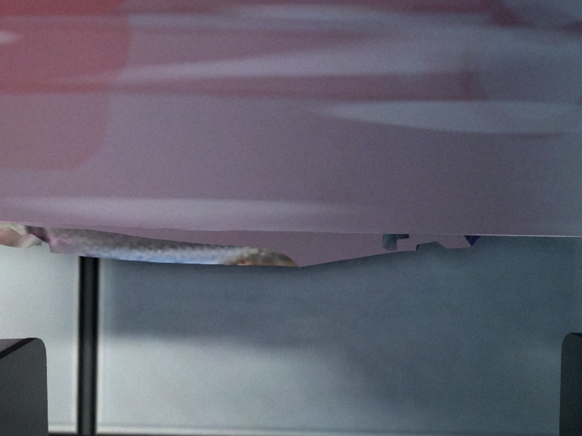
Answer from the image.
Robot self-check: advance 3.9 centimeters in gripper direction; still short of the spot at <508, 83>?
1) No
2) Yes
1) No

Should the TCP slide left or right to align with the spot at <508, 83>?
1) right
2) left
1) right

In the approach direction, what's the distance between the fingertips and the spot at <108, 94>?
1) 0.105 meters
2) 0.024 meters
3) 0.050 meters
2) 0.024 meters

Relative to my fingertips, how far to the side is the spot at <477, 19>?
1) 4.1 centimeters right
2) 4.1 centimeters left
1) 4.1 centimeters right

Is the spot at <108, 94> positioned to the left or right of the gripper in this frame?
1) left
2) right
1) left

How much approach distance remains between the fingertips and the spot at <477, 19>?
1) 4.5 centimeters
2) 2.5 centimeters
2) 2.5 centimeters

